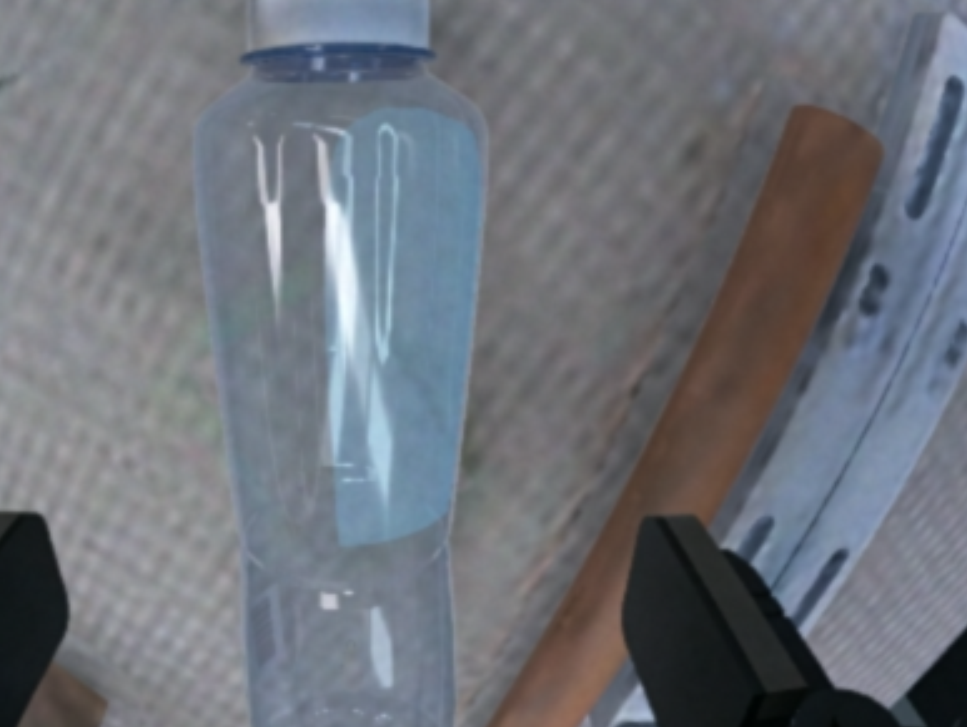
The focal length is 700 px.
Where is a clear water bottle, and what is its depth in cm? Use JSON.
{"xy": [354, 409], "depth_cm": 12.8}
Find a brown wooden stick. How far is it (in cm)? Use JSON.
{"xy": [822, 171], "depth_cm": 13.8}
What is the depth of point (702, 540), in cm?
8.3
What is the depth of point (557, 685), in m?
0.21
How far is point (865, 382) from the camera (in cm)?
17.4
